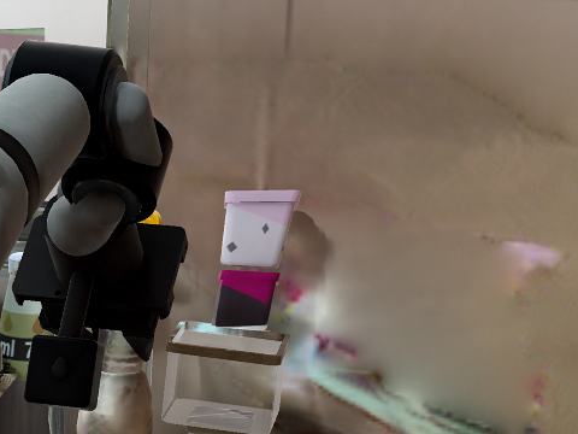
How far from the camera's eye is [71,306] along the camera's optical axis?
3.942ft

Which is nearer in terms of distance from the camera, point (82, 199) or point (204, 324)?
point (82, 199)

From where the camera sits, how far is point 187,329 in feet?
4.853

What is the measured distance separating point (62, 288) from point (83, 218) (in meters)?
0.101

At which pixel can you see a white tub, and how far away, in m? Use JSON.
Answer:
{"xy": [254, 226], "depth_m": 1.411}

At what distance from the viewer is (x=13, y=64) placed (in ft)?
3.623

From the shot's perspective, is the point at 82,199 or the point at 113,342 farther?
the point at 113,342

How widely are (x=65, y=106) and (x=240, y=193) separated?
36.4cm

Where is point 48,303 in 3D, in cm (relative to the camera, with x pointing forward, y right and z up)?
(123.9, -15.2, -5.4)

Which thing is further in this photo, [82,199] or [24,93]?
[82,199]

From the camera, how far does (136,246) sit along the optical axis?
122.8 centimetres

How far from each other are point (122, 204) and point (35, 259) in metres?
0.132

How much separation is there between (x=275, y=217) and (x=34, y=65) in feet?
1.147

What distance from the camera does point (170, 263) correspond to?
48.89 inches

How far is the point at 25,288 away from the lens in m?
1.240

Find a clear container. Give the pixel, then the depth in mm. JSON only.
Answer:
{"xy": [233, 362], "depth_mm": 1401}

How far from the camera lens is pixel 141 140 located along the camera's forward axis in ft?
3.701

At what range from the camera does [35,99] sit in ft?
3.396

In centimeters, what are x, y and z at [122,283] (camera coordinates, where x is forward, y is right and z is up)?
(123.1, -10.5, -4.2)
